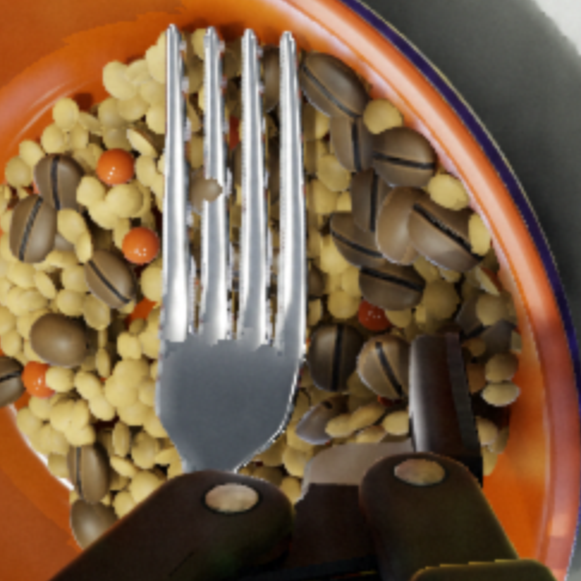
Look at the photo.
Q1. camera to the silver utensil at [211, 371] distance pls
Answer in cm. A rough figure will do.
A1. 20 cm

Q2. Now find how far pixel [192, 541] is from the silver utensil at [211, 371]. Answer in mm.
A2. 85 mm

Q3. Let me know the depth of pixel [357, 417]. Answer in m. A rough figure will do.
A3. 0.19 m

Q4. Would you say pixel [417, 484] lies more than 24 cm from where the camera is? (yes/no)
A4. no

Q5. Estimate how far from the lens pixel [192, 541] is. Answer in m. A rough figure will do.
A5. 0.12 m

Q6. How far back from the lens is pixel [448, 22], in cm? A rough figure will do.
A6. 19 cm

